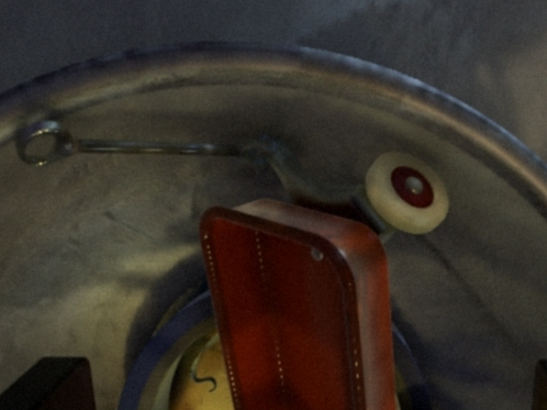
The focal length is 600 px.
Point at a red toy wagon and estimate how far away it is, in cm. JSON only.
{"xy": [289, 394], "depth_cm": 17.8}
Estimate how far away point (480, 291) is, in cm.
18.0
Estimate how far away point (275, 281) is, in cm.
16.1
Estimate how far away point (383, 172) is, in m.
0.135
